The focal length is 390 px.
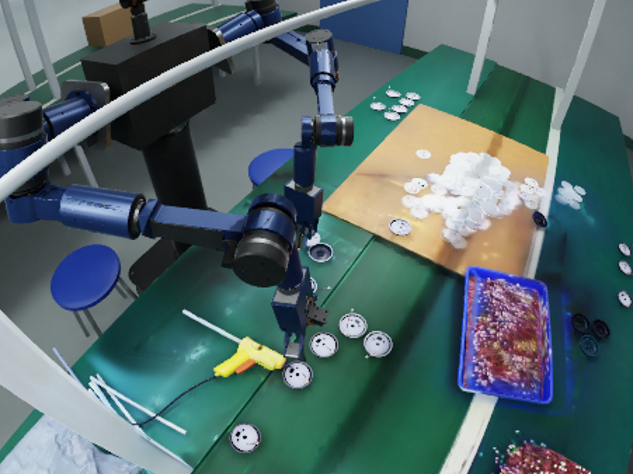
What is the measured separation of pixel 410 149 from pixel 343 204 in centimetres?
41.4

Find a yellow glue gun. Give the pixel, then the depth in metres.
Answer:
(246,347), 0.813 metres

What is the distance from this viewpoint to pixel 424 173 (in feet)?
4.22

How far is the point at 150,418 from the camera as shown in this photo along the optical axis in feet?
2.28

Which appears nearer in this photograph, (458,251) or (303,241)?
(303,241)

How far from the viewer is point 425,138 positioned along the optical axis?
1.45m

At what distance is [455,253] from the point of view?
104.0 centimetres

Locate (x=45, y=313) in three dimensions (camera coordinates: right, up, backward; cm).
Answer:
(-145.2, -37.9, -169.4)

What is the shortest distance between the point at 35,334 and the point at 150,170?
1.30 meters

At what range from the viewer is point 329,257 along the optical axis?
1.02m

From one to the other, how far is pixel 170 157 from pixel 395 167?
0.73m

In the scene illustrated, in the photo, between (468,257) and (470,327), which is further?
(468,257)

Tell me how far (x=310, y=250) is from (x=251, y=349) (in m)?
0.33

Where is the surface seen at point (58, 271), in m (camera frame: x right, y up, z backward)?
(-1.045, -0.119, -1.325)

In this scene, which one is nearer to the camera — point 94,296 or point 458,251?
point 458,251

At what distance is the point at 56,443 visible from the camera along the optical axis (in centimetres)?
59.0

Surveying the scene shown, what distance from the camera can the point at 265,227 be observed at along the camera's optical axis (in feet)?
1.43

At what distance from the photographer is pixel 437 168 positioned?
130.7 centimetres

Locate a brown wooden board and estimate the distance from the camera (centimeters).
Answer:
(367, 206), 115.7 centimeters
